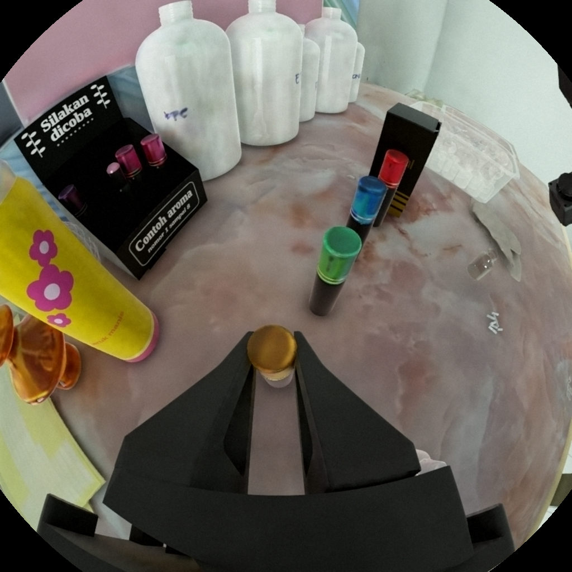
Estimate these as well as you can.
| the gold-capped vial at (x=272, y=365) vs the blue-capped tube at (x=372, y=185) closest | The gold-capped vial |
| camera range to the green-capped tube at (x=331, y=273) | 0.123 m |
| d_depth(the small clear bottle at (x=477, y=268), the yellow spray bottle at (x=60, y=300)) | 0.109 m |
| deeper of the spot at (x=227, y=299) and the spot at (x=227, y=432) | The spot at (x=227, y=299) |
